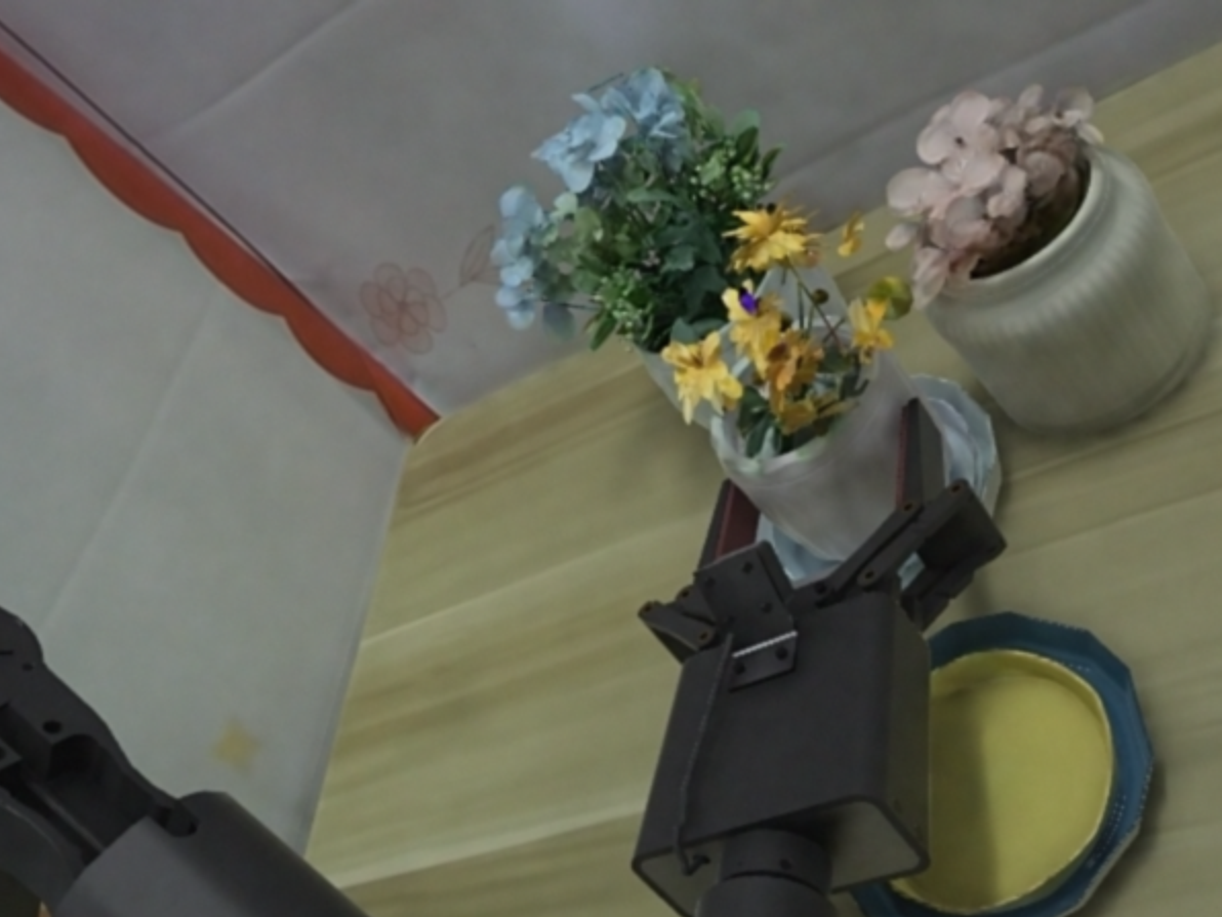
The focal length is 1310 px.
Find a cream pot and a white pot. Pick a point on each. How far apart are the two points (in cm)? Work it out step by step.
Cream pot: at (1034, 230), depth ≈ 52.5 cm
White pot: at (815, 470), depth ≈ 54.8 cm
Difference in the image plane ≈ 12.7 cm
Depth difference = 54.8 − 52.5 = 2.3 cm
Total distance = √(difference in the image plane² + depth difference²) = √(12.7² + 2.3²) = 12.9 cm
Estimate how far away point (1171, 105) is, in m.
0.660
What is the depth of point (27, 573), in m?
0.673
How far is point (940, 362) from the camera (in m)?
0.665
